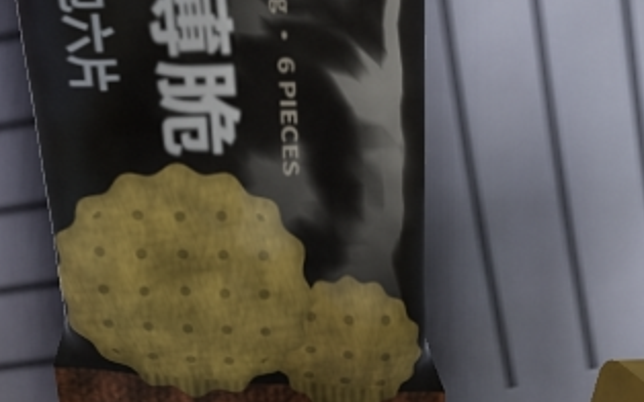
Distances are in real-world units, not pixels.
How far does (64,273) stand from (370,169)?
0.046 metres

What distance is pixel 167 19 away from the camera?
112mm

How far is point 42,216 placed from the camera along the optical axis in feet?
0.431

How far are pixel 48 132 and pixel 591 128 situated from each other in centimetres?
7.9

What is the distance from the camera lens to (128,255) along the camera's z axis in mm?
120

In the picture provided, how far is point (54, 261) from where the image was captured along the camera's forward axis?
0.133 meters

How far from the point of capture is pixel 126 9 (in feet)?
0.367

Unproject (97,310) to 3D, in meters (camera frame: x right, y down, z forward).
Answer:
(-0.032, 0.016, 0.123)

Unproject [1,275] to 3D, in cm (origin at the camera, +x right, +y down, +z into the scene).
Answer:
(-5.1, 1.2, 13.3)

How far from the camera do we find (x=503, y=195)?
0.451ft

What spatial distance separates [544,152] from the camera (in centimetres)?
13.7

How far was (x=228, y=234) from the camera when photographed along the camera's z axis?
0.120 metres
